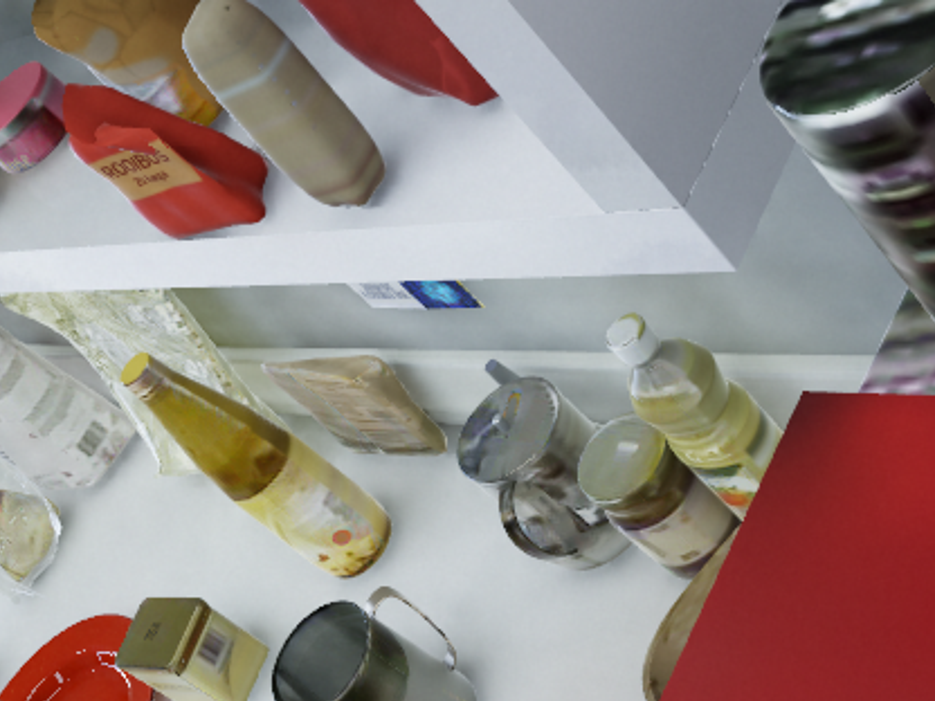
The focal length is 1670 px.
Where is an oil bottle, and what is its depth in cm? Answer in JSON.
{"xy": [742, 434], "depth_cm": 110.1}
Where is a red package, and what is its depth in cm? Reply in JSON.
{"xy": [210, 185], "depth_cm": 80.7}
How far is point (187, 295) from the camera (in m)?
1.525
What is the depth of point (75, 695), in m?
1.597
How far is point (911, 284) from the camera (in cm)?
46.0
